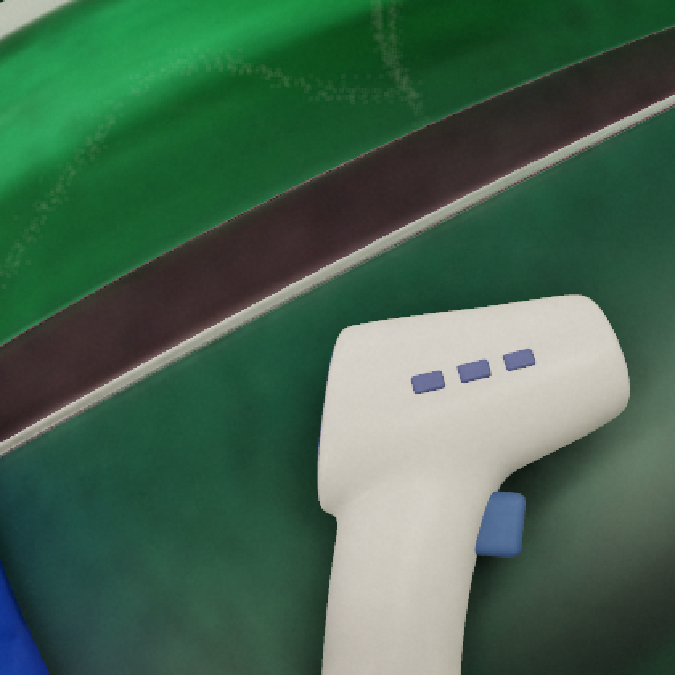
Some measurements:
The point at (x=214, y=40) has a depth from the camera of 31.5 centimeters.
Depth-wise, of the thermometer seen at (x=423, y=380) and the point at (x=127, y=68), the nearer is the thermometer seen at (x=423, y=380).
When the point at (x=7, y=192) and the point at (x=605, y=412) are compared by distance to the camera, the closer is the point at (x=605, y=412).
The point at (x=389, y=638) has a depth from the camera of 14.0 centimeters.
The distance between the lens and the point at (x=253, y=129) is 28.4 centimeters.
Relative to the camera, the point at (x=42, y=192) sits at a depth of 28.5 centimeters.
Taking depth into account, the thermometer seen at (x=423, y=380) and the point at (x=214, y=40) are 25.7 centimeters apart.
